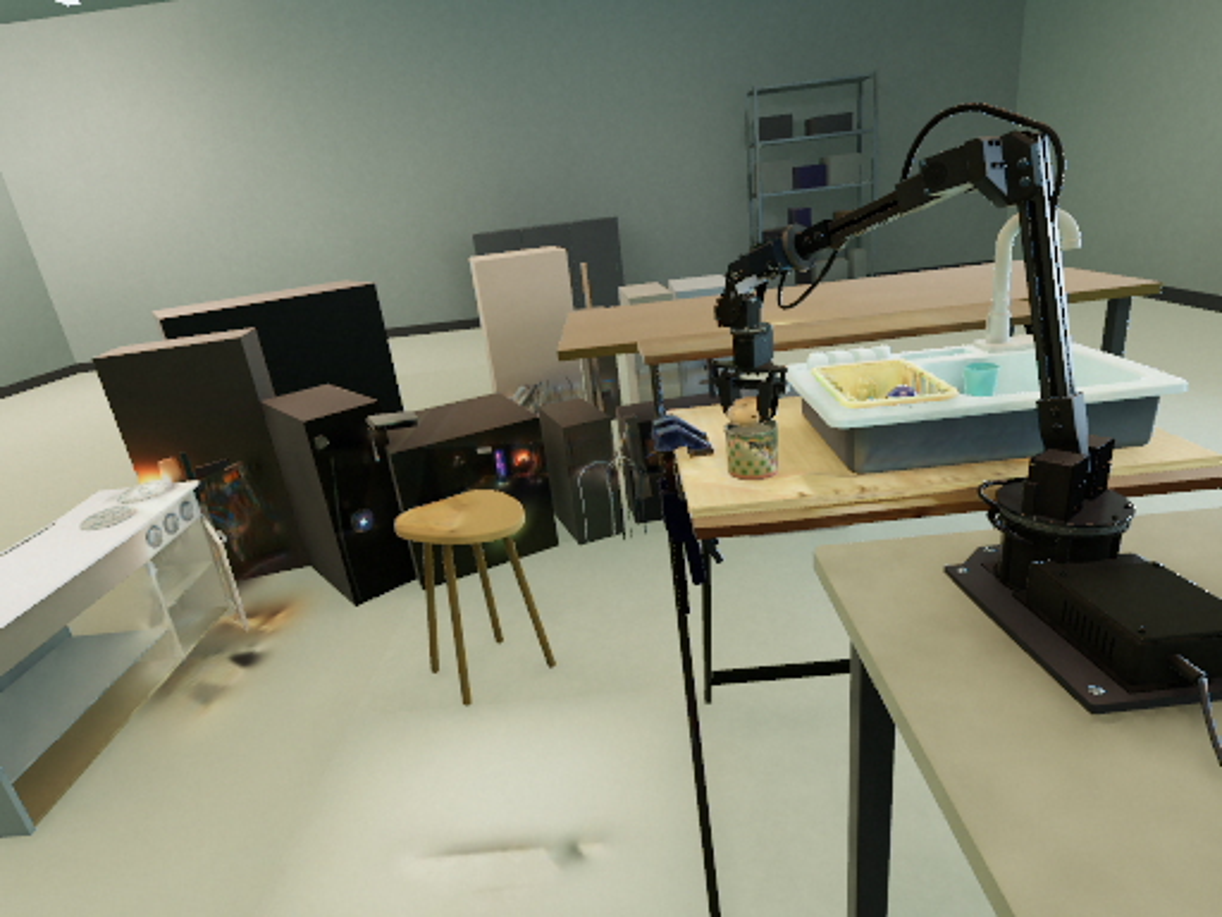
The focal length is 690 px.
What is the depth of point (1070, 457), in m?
0.55
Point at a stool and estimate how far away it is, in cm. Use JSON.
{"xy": [478, 517], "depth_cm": 156.8}
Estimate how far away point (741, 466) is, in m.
0.84
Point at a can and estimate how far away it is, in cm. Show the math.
Location: (743, 466)
Opposite edges: (725, 453), (777, 453)
Size in the image = 777 - 725 = 52 px
Actual size: about 6.2 cm
Distance = focal length * actual size / size in the image = 690 * 6.2 / 52 = 82.3 cm
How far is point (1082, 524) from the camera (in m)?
0.54
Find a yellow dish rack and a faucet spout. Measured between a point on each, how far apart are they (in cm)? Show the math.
Yellow dish rack: at (869, 380), depth: about 91.0 cm
Faucet spout: at (1001, 278), depth: about 93.7 cm
Difference in the image plane: about 23.5 cm
Depth difference = 93.7 - 91.0 = 2.7 cm
Distance = sqrt(difference in the image plane^2 + depth difference^2) = sqrt(23.5^2 + 2.7^2) = 23.7 cm
